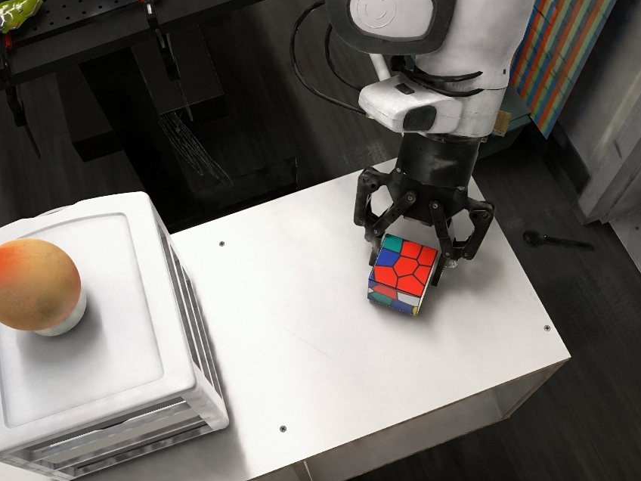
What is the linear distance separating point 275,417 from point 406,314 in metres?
0.179

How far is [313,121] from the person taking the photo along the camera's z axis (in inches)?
74.47

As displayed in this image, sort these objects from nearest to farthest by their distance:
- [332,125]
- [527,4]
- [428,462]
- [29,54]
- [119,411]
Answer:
[119,411] < [527,4] < [29,54] < [428,462] < [332,125]

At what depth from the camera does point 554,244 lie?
170.6cm

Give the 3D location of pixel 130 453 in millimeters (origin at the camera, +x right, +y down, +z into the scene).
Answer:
(-193, 216, 696)

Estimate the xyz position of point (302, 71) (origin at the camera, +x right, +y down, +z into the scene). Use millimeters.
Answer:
(-51, -482, 1967)

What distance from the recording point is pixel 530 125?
5.941 feet

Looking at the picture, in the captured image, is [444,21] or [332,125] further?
[332,125]

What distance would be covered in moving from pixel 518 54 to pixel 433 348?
1.076 metres

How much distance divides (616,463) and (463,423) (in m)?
0.674

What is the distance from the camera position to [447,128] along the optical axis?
624 mm

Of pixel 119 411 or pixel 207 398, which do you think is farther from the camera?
pixel 207 398

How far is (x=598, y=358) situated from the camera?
5.186 feet

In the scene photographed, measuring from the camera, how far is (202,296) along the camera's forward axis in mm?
776

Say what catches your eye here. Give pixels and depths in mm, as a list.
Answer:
- peach [37,277]: 510 mm
- colored puzzle cube [390,285]: 711 mm

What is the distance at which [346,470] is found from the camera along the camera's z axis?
978mm

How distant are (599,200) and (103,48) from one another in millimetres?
1148

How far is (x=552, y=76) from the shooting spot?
150.9cm
